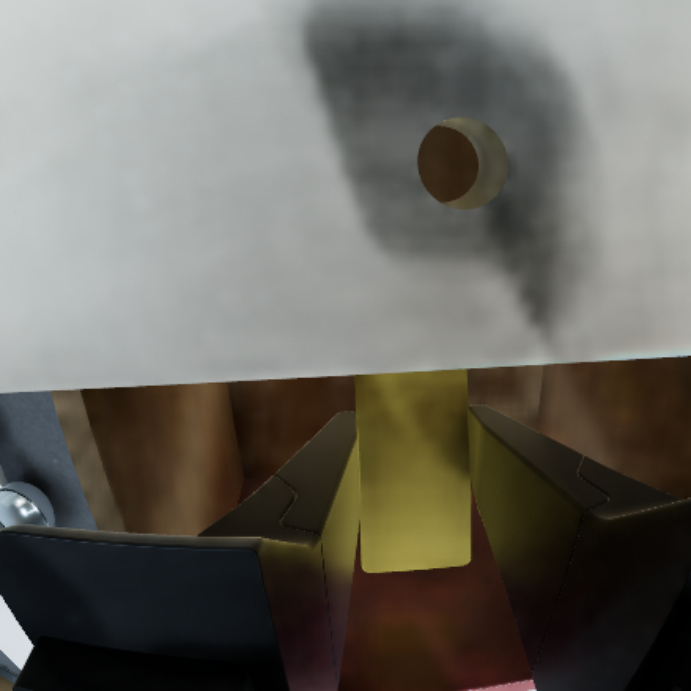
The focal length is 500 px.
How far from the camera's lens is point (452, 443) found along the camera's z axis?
0.104m

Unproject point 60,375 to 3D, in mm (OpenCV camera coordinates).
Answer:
(-30, 3, 47)

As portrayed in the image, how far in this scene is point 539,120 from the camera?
1.58 inches

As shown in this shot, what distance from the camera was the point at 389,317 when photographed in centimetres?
4.6

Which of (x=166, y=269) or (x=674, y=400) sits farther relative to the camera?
(x=674, y=400)

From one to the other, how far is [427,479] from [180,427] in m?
0.055

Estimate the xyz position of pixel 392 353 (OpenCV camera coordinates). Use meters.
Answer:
(0.004, 0.001, 0.048)

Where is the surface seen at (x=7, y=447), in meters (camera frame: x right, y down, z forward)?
(-0.144, 0.042, 0.176)

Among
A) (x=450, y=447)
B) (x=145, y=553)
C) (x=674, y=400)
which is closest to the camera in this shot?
(x=145, y=553)

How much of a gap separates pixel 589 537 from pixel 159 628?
0.051 meters

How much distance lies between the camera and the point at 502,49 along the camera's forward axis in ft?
0.124

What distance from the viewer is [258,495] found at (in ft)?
0.221

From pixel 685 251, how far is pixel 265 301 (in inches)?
1.73

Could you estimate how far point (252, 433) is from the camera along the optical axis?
15.8 centimetres

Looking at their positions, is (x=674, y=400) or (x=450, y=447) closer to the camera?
(x=674, y=400)

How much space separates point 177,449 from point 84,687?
68 mm

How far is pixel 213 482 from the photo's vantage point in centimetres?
12.6

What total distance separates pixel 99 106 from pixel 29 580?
4.4 cm

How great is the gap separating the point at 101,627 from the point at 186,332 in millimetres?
30

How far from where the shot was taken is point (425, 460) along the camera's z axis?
10.4 centimetres

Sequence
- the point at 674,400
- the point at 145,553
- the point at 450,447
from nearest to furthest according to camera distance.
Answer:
the point at 145,553, the point at 674,400, the point at 450,447

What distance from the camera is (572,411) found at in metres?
0.132
